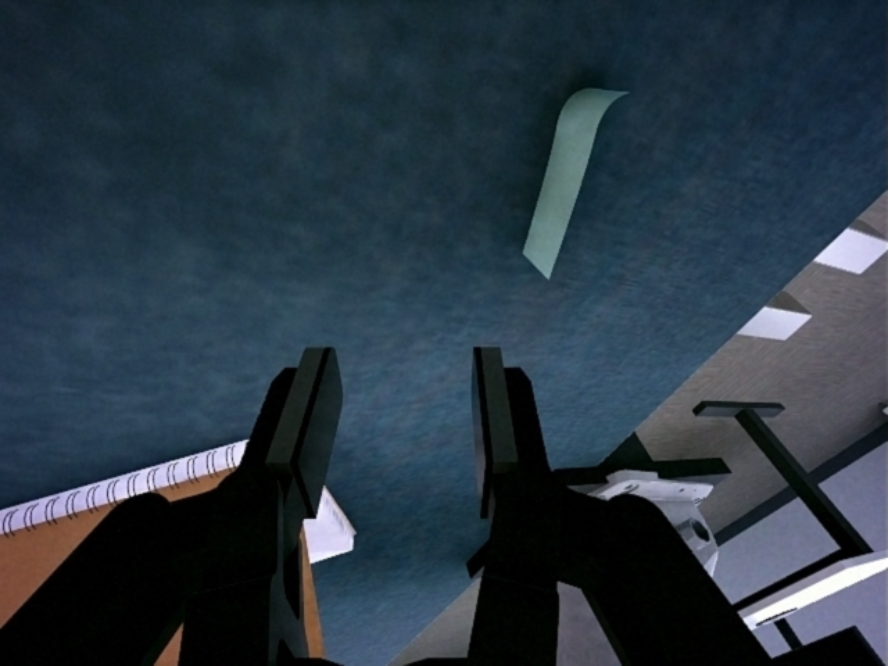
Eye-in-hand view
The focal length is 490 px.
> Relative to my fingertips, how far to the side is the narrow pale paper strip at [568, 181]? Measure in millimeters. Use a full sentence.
The left/right gap between the gripper fingers and the narrow pale paper strip at [568, 181] measures 54mm right.
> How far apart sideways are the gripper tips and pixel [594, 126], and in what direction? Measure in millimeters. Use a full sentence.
In the left-right direction, pixel [594, 126] is displaced from the claw by 57mm right.
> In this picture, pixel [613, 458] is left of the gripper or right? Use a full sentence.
Compared with the jaws, pixel [613, 458] is off to the right.
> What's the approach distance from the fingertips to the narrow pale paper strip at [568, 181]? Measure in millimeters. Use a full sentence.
Measured along the approach axis, the fingertips are short of the narrow pale paper strip at [568, 181] by 75mm.
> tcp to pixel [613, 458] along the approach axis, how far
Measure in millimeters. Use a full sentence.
Moving straight along its axis, the tool tip reaches the level of pixel [613, 458] after 167mm.
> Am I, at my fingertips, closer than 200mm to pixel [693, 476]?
no
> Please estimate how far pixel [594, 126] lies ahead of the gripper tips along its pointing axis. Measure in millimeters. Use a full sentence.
The forward offset of pixel [594, 126] from the gripper's fingertips along the tool axis is 68mm.
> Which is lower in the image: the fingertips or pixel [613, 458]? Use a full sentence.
In the image, pixel [613, 458] appears lower than the fingertips.
